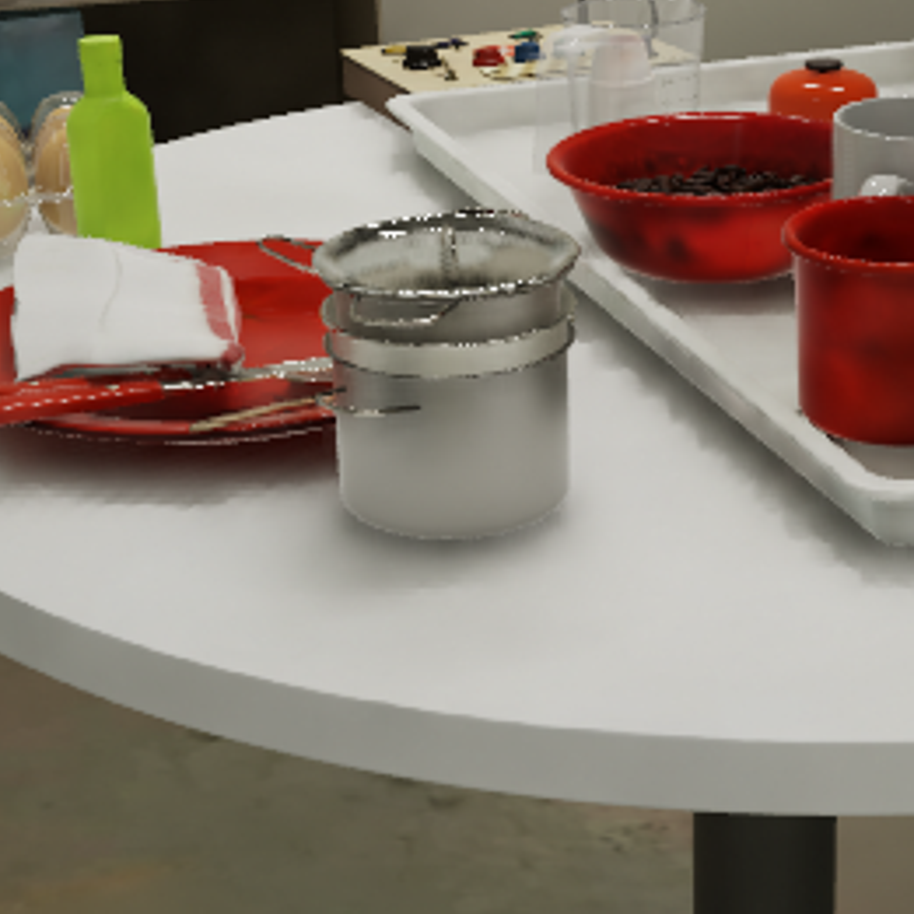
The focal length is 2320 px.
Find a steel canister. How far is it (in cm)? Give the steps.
Position in the image: (481, 449)
Edge pixels: (336, 440), (570, 423)
Size in the image = √((570 − 336)² + (440 − 423)²) = 235 px
Actual size ≈ 8.8 cm
Distance = focal length × actual size ÷ size in the image = 2320 × 8.8 ÷ 235 = 86.9 cm
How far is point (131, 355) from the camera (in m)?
0.957
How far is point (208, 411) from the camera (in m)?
0.988
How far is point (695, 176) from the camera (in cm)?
118.9
